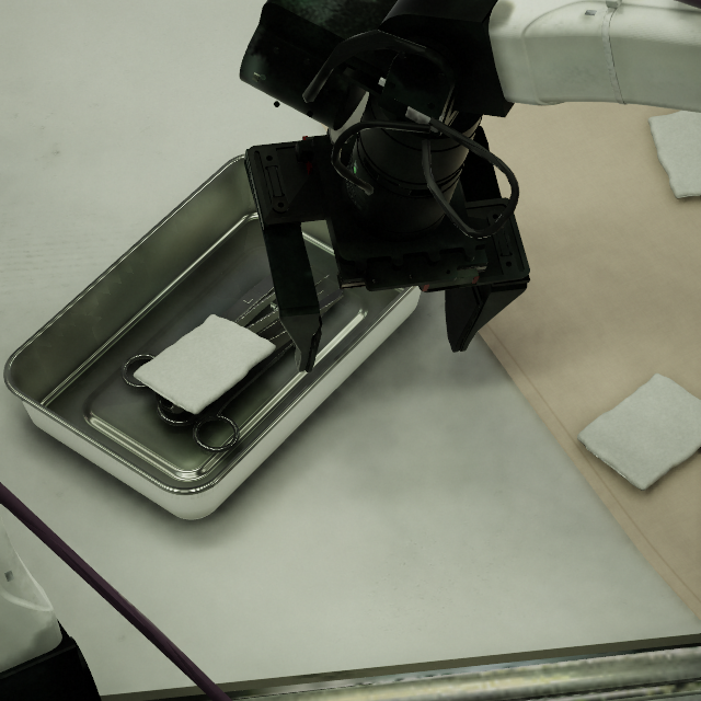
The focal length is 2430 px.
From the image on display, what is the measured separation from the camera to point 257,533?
1.376 m

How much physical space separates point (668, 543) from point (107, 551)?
0.316 m

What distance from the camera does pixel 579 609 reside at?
4.379 feet

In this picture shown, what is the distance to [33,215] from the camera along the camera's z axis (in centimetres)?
154.4

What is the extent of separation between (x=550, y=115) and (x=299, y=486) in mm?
337

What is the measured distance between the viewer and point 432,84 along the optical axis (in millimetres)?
1144

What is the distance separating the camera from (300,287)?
1.295 m

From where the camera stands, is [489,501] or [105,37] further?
[105,37]

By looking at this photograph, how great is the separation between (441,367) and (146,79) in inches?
12.60

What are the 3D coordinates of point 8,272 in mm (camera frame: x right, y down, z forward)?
(-214, -49, 1513)

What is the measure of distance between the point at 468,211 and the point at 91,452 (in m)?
0.261

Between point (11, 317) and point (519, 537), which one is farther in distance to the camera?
point (11, 317)

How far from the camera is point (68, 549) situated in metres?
1.069

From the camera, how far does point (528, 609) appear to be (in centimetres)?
133.6

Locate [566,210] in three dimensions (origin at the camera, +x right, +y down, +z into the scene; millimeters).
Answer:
(136, -88, 1526)

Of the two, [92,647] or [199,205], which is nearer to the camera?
[92,647]

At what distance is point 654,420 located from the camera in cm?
140.8

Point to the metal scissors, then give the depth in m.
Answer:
[223,400], 1.425 m
